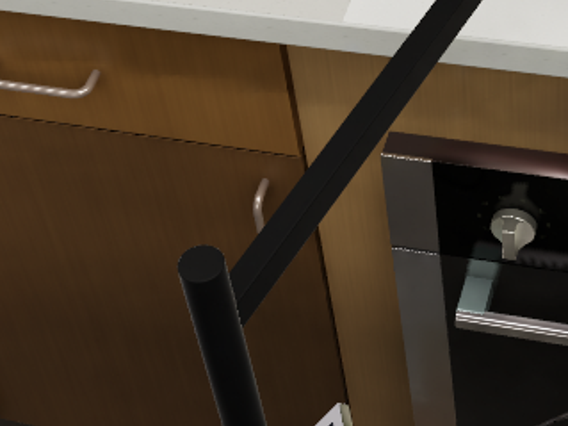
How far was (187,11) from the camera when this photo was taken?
1.332 metres

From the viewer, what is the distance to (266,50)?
1.367 m

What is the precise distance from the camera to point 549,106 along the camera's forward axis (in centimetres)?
132.5

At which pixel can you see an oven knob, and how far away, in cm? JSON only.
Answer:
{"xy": [506, 229], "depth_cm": 136.9}

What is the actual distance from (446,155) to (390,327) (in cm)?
30.4

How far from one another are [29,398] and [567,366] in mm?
715

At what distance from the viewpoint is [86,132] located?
1.530 meters

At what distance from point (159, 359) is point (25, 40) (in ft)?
1.583

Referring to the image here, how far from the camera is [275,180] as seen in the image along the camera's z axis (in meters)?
1.501

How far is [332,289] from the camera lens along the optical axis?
1611 millimetres

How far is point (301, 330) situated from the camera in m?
1.678

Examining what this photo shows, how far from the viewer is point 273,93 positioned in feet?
4.613

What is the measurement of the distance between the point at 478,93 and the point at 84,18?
33.5cm

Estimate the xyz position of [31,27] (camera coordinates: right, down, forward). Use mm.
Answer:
(-222, -162, 1434)

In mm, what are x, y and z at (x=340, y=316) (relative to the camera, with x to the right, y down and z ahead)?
(57, 102, 1641)
